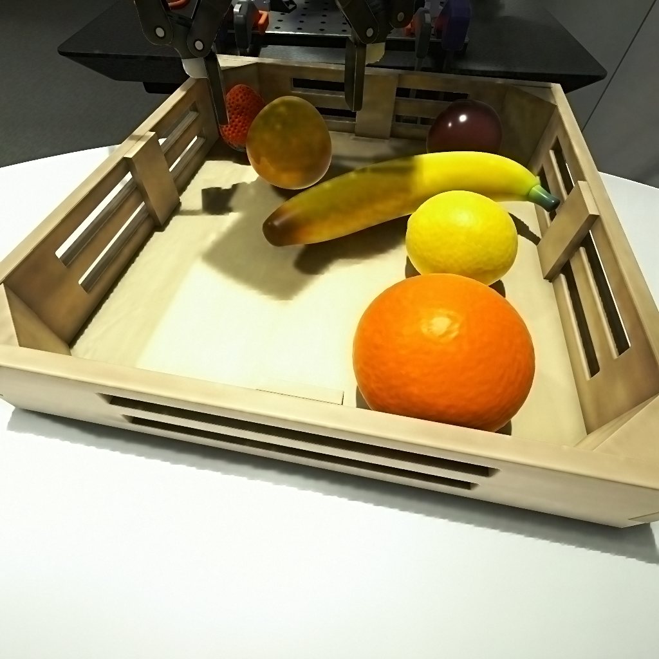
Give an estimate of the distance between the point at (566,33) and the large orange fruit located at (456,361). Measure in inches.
22.8 inches
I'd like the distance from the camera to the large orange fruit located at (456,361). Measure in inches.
4.7 inches
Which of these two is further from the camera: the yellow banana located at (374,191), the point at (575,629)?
the yellow banana located at (374,191)
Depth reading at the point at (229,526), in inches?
5.9 inches
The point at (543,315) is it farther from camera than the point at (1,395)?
yes
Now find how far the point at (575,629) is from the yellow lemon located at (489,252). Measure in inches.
6.1 inches
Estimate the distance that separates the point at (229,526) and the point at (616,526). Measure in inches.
6.2 inches
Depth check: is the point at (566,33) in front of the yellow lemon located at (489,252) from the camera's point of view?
no
